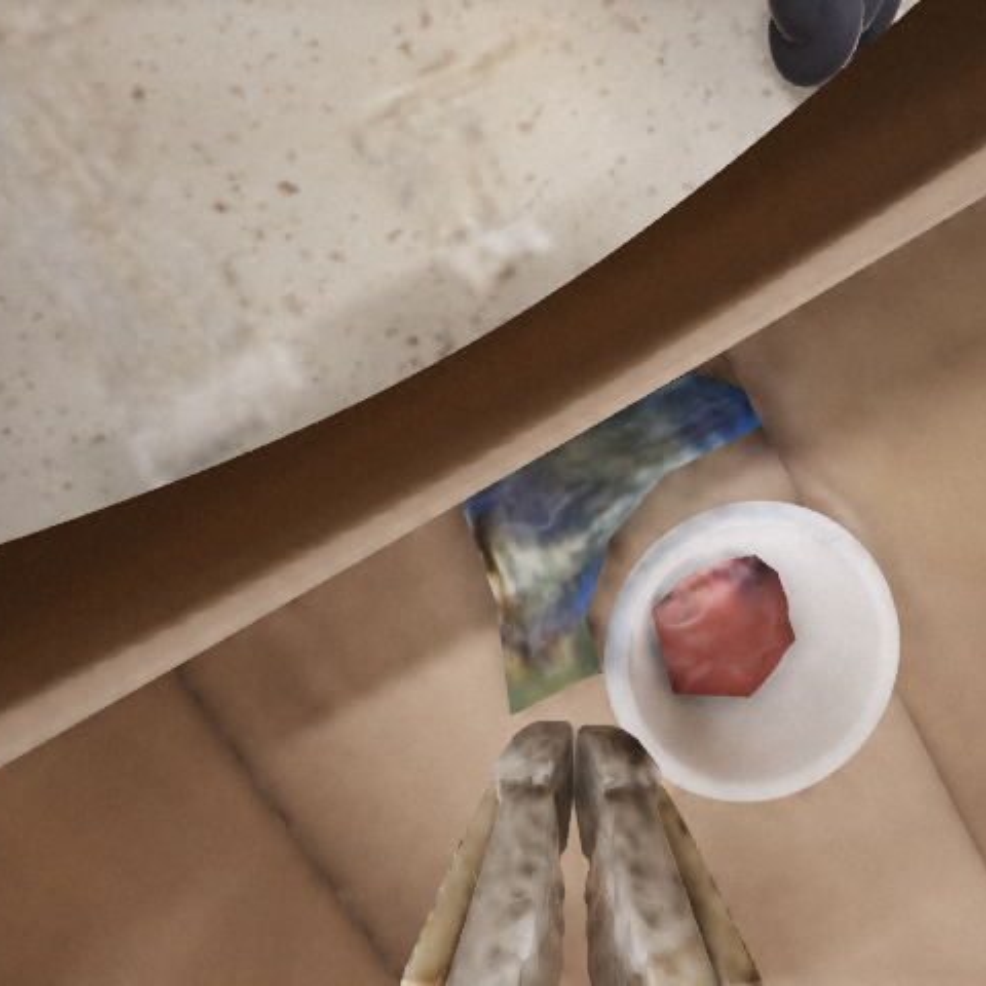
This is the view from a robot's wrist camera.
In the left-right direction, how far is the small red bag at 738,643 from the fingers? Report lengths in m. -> right: 0.085m
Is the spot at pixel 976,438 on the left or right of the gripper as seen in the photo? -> right
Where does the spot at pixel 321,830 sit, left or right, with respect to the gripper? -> left
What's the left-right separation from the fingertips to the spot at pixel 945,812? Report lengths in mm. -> right: 222mm
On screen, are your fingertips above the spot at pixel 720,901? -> yes
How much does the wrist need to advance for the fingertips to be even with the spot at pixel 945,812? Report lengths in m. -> 0.071m
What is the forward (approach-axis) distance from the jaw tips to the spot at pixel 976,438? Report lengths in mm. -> 61mm
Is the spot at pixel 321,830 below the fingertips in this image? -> yes
